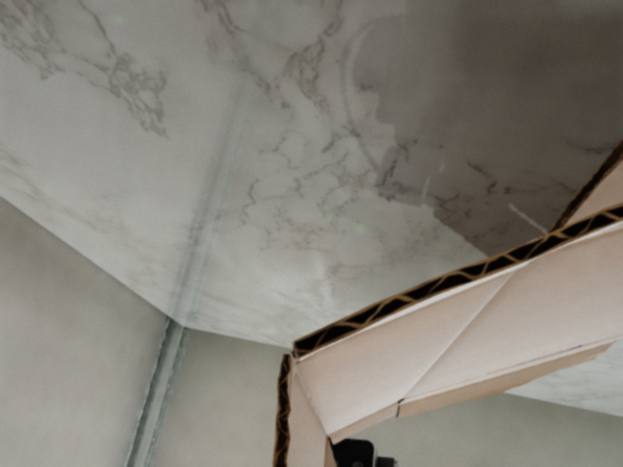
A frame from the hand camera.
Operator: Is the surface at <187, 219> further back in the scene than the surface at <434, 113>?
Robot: Yes
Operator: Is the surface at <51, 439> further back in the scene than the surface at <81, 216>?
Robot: Yes
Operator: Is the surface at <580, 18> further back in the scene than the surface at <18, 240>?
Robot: No
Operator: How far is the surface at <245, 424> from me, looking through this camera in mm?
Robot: Around 866 mm
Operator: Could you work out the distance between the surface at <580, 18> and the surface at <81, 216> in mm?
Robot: Around 375 mm
